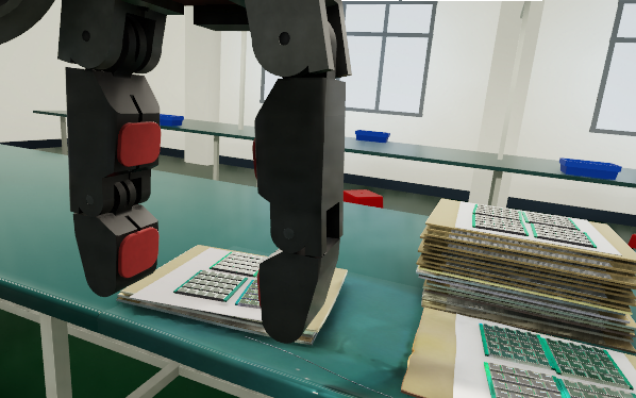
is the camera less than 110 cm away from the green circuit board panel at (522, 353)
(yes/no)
Yes

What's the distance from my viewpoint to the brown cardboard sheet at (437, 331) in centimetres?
~73.1 cm

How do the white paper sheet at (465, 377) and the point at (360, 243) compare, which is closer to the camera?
The white paper sheet at (465, 377)

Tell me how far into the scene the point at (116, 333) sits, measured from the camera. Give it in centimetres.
~69.9 cm

